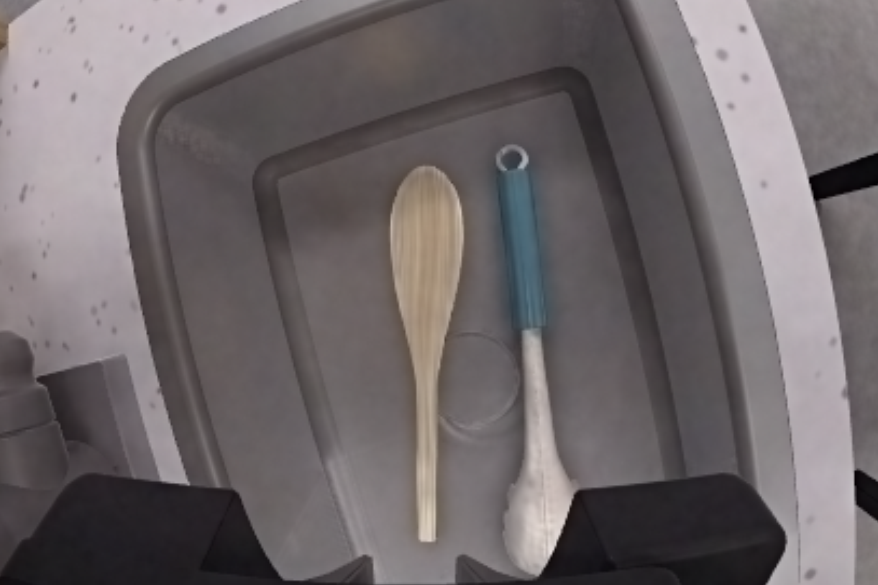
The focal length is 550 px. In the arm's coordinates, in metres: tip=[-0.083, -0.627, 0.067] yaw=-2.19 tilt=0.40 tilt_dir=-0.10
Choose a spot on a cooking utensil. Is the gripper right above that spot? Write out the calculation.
Cooking utensil: at (542, 491)
Going straight down, the gripper lands at: (452, 477)
Gap right in the picture: about 0.037 m
Gap up in the picture: about 0.004 m
Picture right, in the arm's axes = (cos(yaw), sin(yaw)) = (cos(-2.19), sin(-2.19)) = (-0.580, -0.814)
Picture up, in the arm's axes = (-sin(yaw), cos(yaw)) = (0.814, -0.580)
Move = gap right * picture right + gap up * picture up = 0.037 * (-0.580, -0.814) + 0.004 * (0.814, -0.580) = (-0.018, -0.032) m
New position = tip + move = (-0.083, -0.627) + (-0.018, -0.032) = (-0.101, -0.659) m
Distance to move = sqrt((-0.018)^2 + (-0.032)^2) = 0.037 m
Lined up (within 0.02 m)? 0.037 >= 0.02, so no
